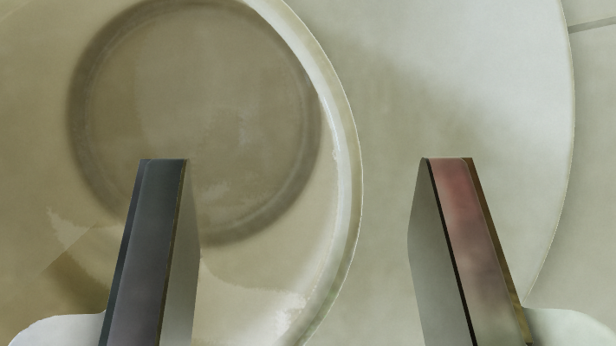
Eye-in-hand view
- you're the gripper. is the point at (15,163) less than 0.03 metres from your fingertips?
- No.
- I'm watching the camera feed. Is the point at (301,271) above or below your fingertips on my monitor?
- Below.
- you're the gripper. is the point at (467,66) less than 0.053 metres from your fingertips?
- No.
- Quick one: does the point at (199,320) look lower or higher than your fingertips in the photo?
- Lower.
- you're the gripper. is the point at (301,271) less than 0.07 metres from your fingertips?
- Yes.
